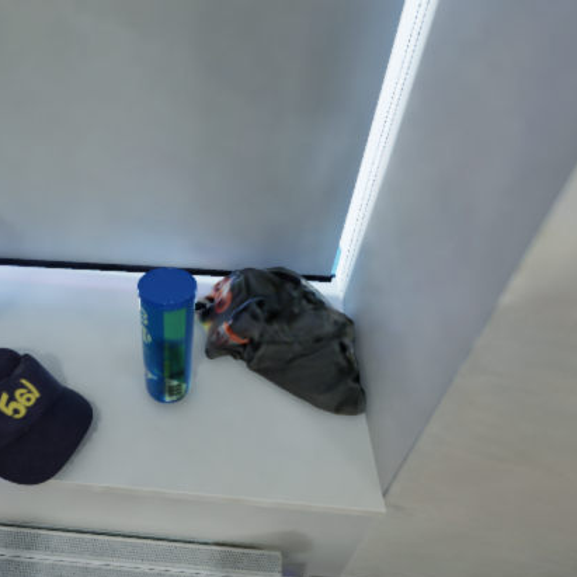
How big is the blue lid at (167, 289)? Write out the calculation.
Physical span: about 7.8 cm
Edges: (137, 289), (197, 289)
Span in the image = 197 - 137 = 60 px
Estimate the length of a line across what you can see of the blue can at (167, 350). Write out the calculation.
Physical span: about 7.3 cm
Edges: (142, 350), (193, 350)
Span in the image = 193 - 142 = 51 px
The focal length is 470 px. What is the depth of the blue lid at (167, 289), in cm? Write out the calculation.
Depth = focal length * physical span / span in the image = 470 * 7.8 / 60 = 61.1 cm
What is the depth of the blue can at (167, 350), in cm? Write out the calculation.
Depth = focal length * physical span / span in the image = 470 * 7.3 / 51 = 67.3 cm
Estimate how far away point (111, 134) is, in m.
0.739
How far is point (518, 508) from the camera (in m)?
0.624
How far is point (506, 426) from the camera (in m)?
0.514
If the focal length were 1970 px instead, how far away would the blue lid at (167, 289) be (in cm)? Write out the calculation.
Depth = focal length * physical span / span in the image = 1970 * 7.8 / 60 = 256.1 cm
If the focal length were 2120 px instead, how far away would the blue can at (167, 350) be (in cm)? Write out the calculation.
Depth = focal length * physical span / span in the image = 2120 * 7.3 / 51 = 303.5 cm
